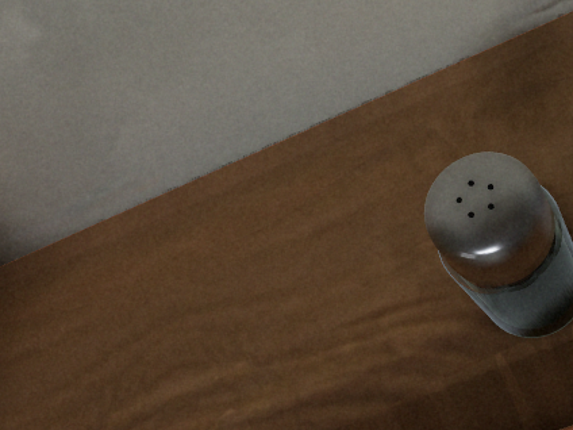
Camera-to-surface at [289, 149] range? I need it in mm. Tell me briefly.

That's 345 mm.

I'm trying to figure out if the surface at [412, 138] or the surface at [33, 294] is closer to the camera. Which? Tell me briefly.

The closer one is the surface at [412, 138].

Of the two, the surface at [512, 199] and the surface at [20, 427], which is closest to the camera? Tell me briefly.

Going with the surface at [512, 199].

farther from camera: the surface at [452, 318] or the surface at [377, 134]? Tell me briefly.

Farther: the surface at [377, 134]

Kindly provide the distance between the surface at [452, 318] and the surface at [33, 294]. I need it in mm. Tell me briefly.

About 223 mm, straight-line.

